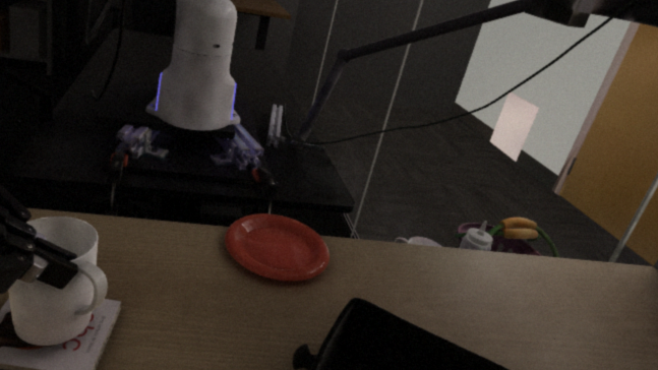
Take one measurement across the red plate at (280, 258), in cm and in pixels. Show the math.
Physical size ~ 13.3 cm
Edges: (225, 234), (329, 260)
Size in the image = sqrt((329 - 225)**2 + (260 - 234)**2) = 107 px
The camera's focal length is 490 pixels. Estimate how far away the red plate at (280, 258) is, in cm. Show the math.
Depth = focal length * physical size / size in the image = 490 * 13.3 / 107 = 60.9 cm
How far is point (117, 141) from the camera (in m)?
0.929
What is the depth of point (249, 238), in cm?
63.1
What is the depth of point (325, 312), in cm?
53.3
